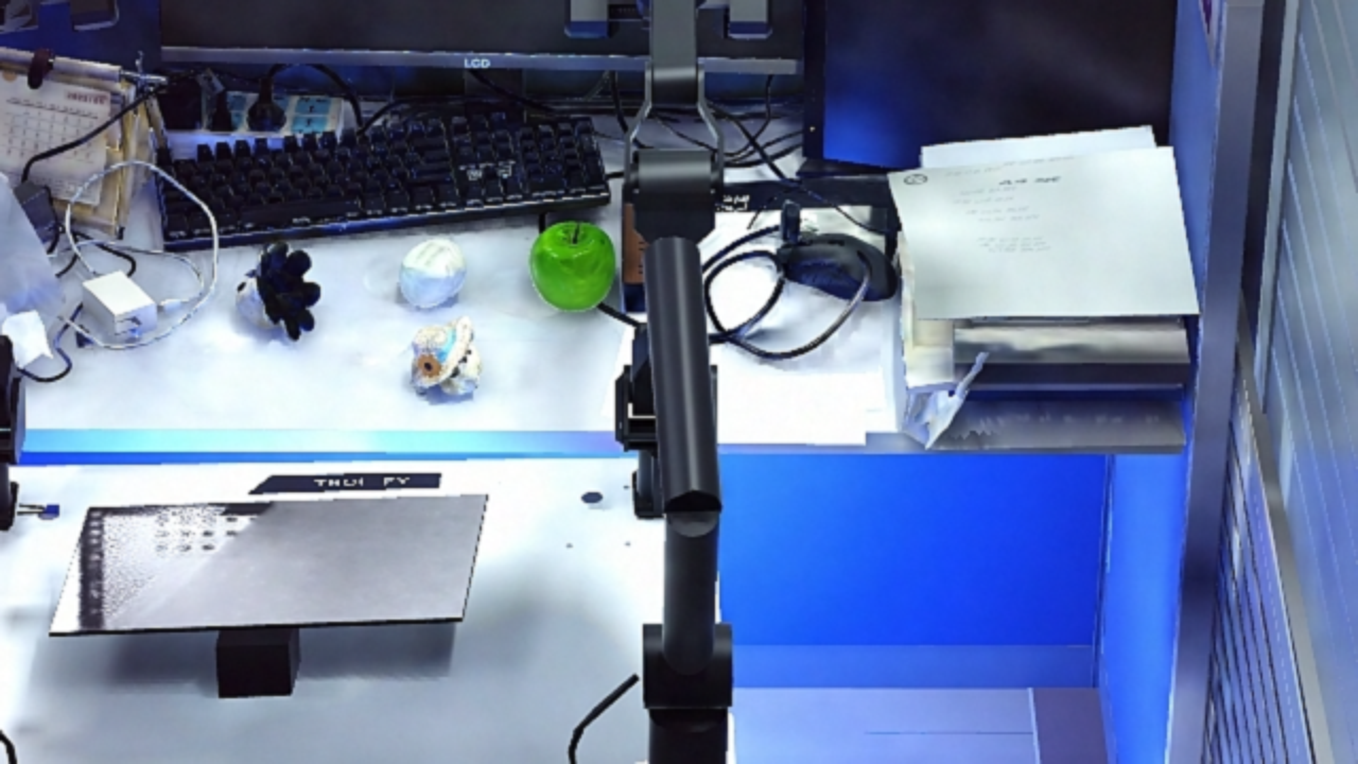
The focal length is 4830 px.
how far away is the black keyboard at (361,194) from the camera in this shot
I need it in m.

4.64

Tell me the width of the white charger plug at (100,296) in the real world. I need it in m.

0.05

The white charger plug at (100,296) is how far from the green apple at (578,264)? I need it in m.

0.44

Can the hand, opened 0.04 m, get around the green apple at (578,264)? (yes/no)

no

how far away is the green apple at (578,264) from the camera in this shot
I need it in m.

4.49

